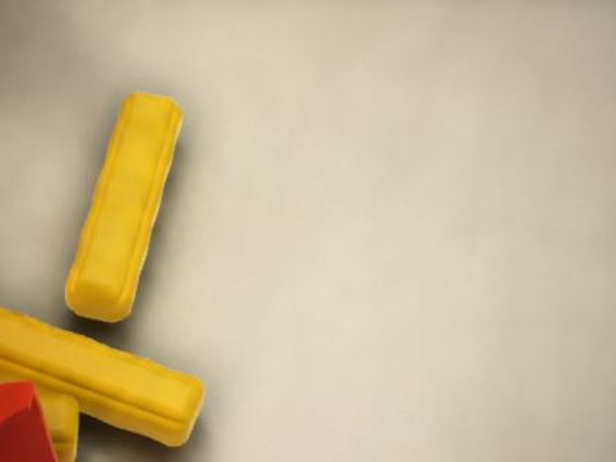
Which object has the greater depth, the spot at (570,64) or the spot at (520,449)? Return JSON. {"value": "spot at (570,64)"}
What's the camera depth reading for the spot at (225,417) (centimetres)? Return JSON. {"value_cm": 29.2}
Can you tell how far the spot at (553,220) is from the camera (centimetres)? Return JSON. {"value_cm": 32.9}
Find the distance between the spot at (563,205) and the camera. (Unit: centimetres) Return JSON. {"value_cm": 33.2}
